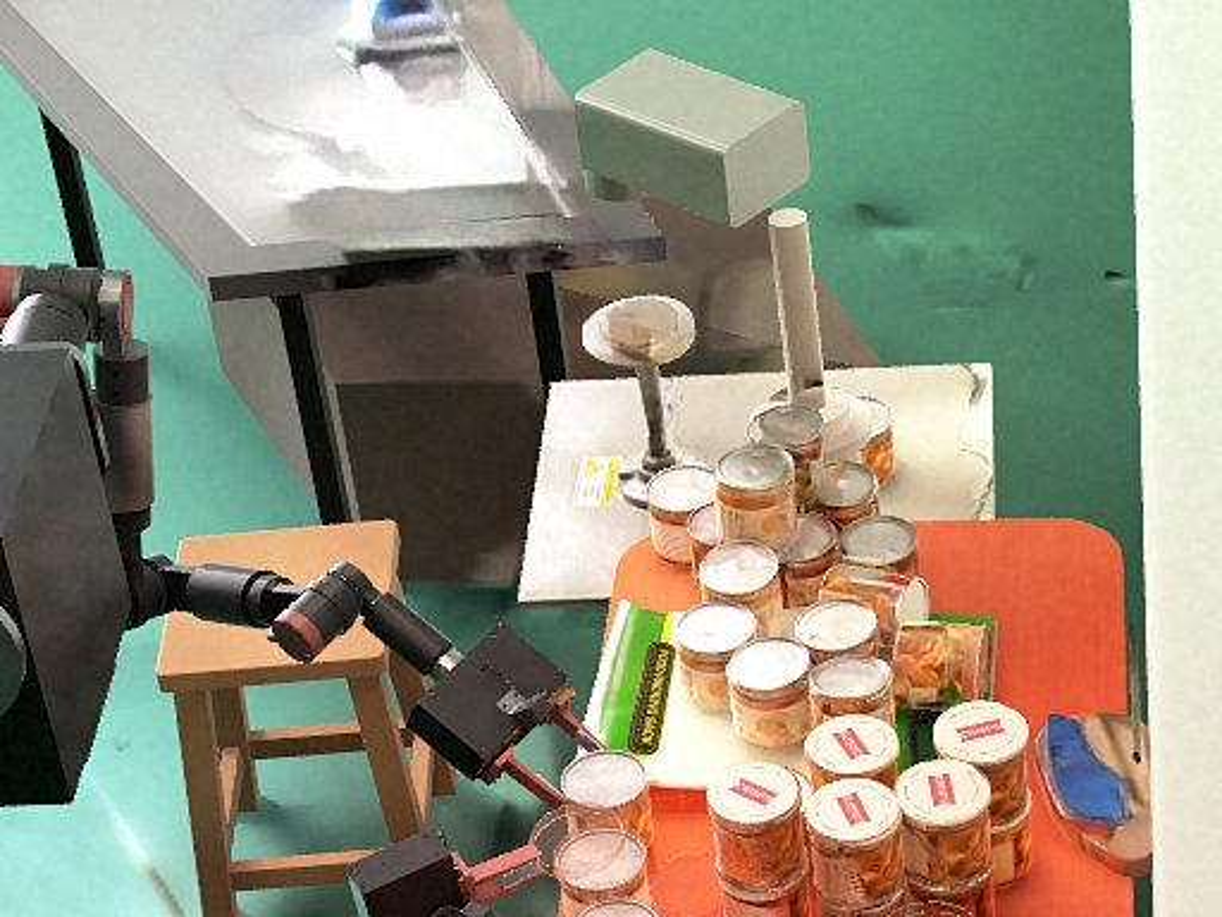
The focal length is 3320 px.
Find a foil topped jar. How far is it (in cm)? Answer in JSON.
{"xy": [784, 719], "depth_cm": 327.4}
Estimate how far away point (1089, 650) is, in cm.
340.8
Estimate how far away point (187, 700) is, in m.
4.05
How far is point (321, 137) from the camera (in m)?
4.64
